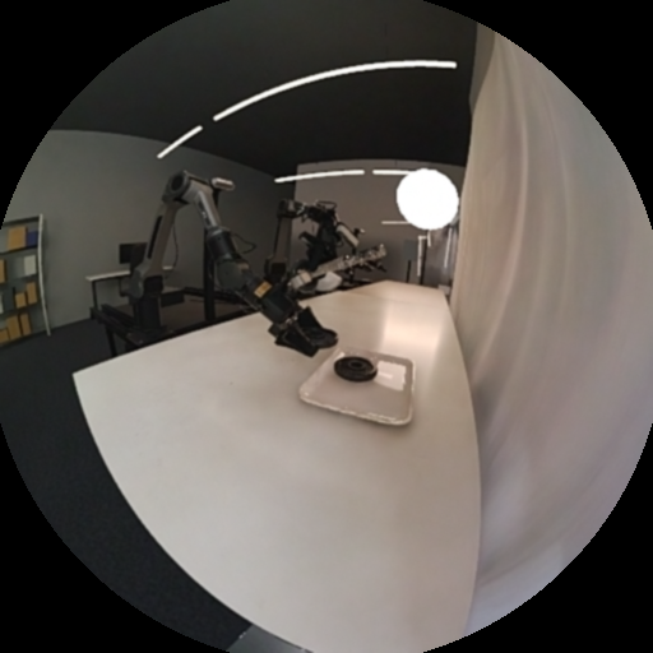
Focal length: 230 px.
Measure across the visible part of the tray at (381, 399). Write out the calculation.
True size ≈ 19.7 cm
Edges: (312, 373), (414, 394)
Size in pixels = √((414 - 312)² + (394 - 373)²) = 104 px
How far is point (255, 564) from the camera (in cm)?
12.0
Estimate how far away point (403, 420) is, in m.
0.325
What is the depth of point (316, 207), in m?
0.715
